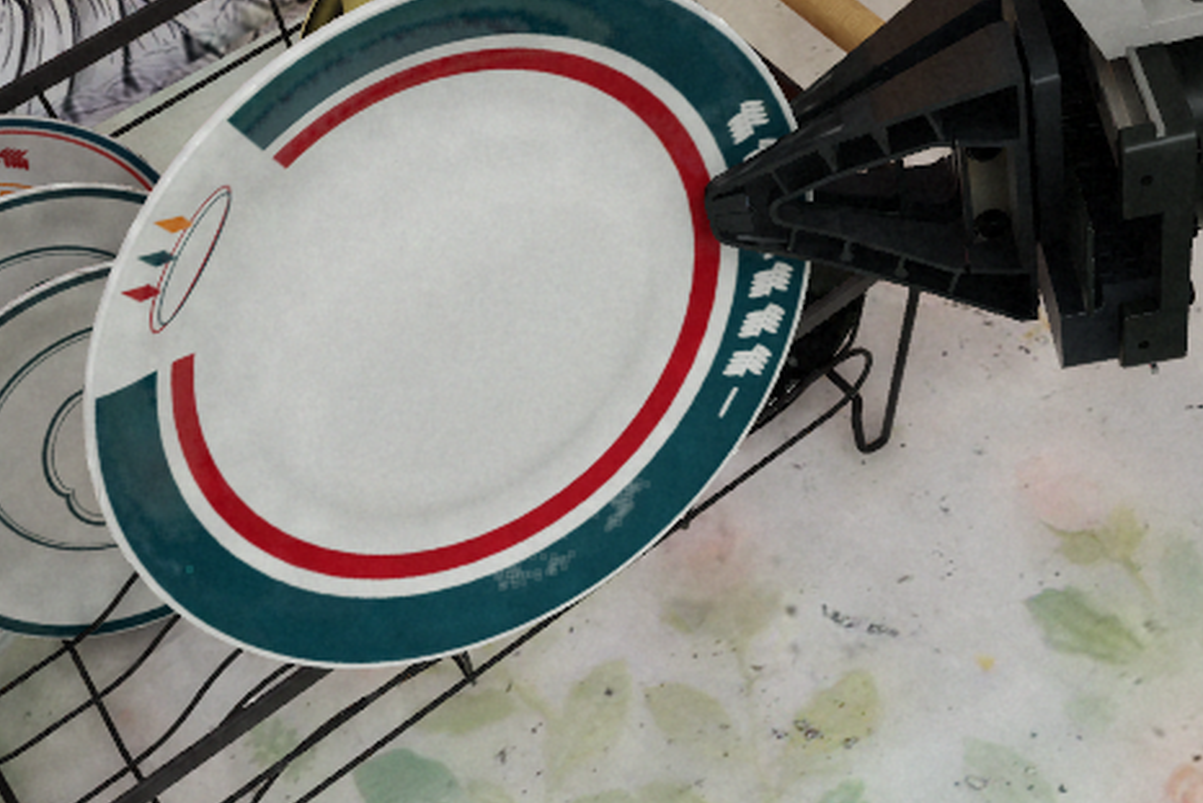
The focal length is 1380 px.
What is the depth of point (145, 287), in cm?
26.0
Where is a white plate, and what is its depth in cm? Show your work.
Position in the image: (440, 251)
Endpoints: (162, 600), (732, 30)
Size in pixels = √((732 - 162)² + (600 - 30)²) = 806 px
True size ≈ 17.6 cm
Depth = focal length · true size / size in pixels = 1380 · 17.6 / 806 = 30.1 cm
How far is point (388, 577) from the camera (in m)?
0.354
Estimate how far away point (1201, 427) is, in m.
0.618
